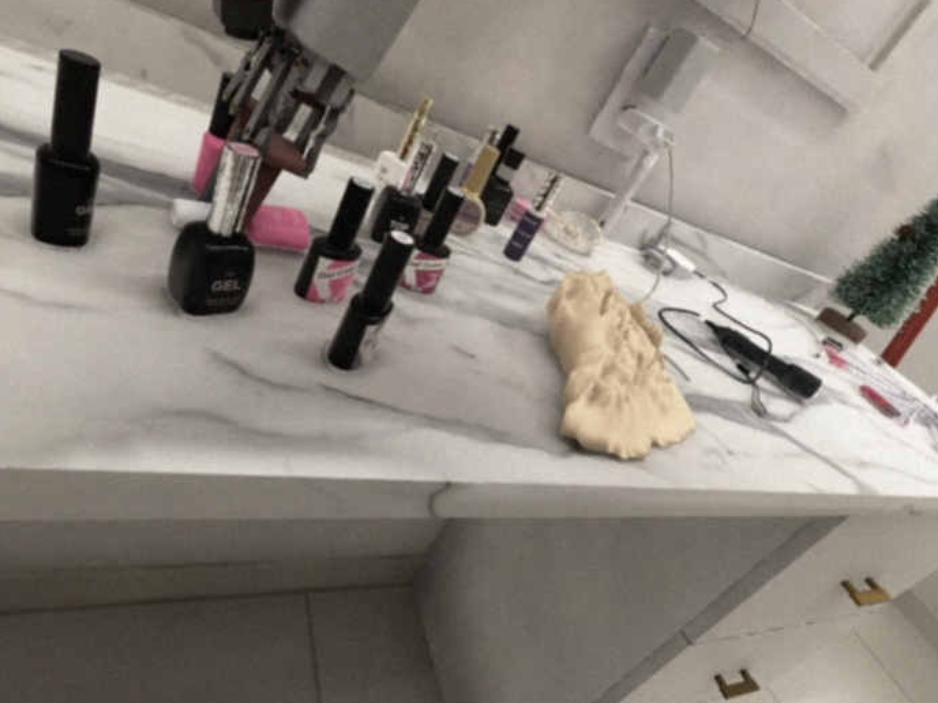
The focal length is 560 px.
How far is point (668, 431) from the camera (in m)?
0.395
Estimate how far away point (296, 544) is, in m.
1.022
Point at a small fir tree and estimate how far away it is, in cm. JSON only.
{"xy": [927, 237], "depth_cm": 82.5}
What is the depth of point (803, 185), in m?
0.852
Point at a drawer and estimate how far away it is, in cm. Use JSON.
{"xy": [758, 662], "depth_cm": 84.2}
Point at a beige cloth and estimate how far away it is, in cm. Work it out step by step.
Position in the image: (630, 399)
Edge pixels: (572, 272), (638, 457)
Apparent size = sqrt((638 - 572)**2 + (457 - 272)**2) = 196 px
Actual size ~ 13.4 cm
Distance from the camera = focal length * actual size / apparent size = 560 * 13.4 / 196 = 38.3 cm
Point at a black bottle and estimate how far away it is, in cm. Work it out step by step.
Position in the image: (353, 337)
Edge pixels: (342, 370), (369, 307)
Apparent size = sqrt((369 - 342)**2 + (370 - 307)**2) = 69 px
Actual size ~ 3.7 cm
Distance from the camera = focal length * actual size / apparent size = 560 * 3.7 / 69 = 30.0 cm
